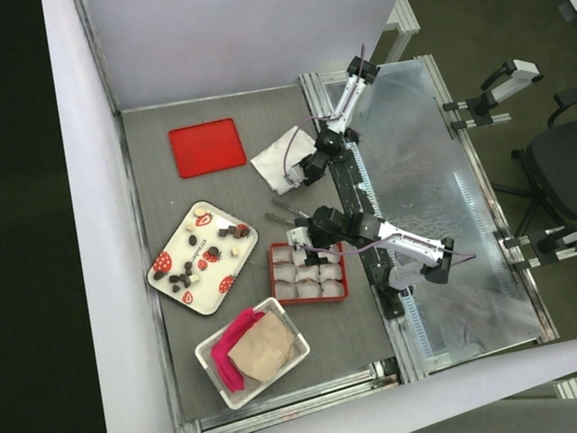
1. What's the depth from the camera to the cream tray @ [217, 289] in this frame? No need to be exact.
1.6 m.
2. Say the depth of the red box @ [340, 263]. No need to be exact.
1.7 m.
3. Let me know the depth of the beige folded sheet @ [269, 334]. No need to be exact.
1.5 m.
